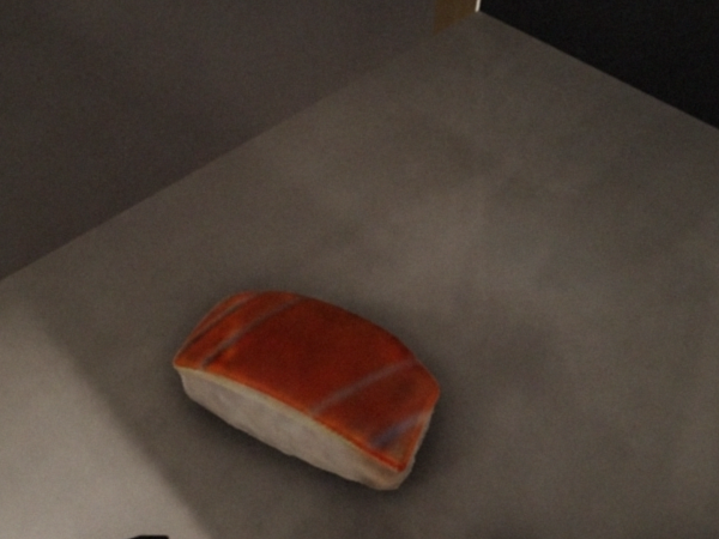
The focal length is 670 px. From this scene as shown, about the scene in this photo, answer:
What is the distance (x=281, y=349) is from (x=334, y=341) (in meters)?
0.01

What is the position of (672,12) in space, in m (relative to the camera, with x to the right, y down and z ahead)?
(0.105, -0.086, 0.226)

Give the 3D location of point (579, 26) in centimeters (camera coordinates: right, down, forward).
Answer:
(8.3, -9.2, 25.5)

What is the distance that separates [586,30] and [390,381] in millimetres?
176

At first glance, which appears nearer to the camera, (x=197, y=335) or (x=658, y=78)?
(x=197, y=335)

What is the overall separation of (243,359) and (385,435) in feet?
0.11

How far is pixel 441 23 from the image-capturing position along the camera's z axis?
0.899ft

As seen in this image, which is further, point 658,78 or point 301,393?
point 658,78

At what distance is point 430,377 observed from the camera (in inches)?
6.04

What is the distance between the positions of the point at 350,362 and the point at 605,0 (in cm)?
17.6

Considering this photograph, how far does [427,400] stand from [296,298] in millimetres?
38

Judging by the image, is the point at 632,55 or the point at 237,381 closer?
the point at 237,381

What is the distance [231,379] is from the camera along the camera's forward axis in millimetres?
144

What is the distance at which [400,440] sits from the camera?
14.3cm

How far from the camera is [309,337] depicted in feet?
0.48

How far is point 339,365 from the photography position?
144 millimetres

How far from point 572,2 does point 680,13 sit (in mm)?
41

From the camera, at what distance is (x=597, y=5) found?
24.5 centimetres

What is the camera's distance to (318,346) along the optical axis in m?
0.15

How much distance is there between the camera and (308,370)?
0.467 ft

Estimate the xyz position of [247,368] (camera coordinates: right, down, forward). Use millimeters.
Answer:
(-24, 21, 144)
